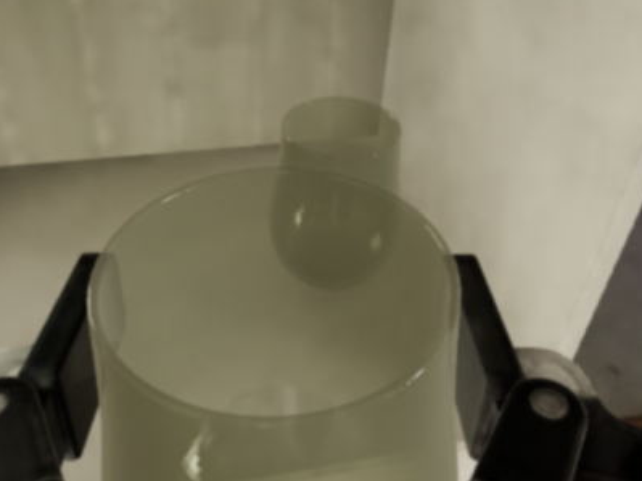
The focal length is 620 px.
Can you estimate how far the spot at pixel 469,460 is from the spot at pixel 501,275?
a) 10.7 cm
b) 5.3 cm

a)

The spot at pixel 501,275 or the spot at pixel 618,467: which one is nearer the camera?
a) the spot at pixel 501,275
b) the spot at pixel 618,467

b)

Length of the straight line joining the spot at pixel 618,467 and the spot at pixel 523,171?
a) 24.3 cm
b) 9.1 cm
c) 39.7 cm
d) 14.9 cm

a)

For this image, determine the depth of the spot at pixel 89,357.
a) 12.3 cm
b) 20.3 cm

a)

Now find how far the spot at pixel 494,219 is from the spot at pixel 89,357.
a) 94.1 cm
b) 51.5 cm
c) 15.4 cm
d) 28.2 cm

d)

